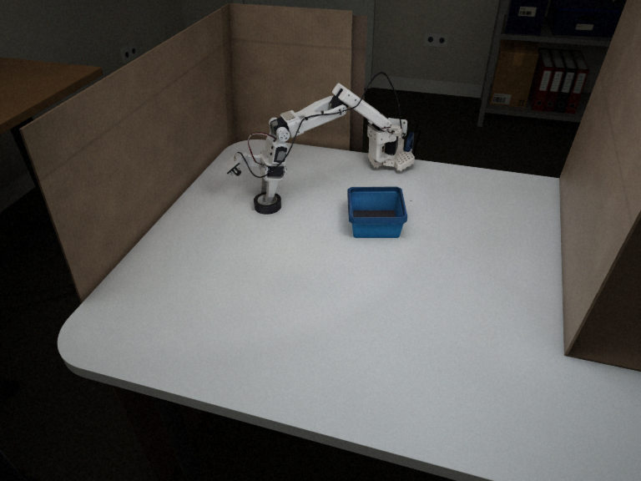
Query: Is the surface at 115,429 at a shallower depth than the black tape roll at 260,210? Format: JSON
Result: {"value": false}
Query: From this vantage point, how far off is the blue box at 387,218 (cm)? Format: JSON
Result: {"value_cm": 94.4}
Query: Depth reading at the surface at 394,326 (cm)? Format: JSON
Result: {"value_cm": 80.8}
Query: Q: distance between the blue box at 387,218 and the black tape roll at 260,210 (cm)? Format: JSON
Result: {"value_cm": 27.6}
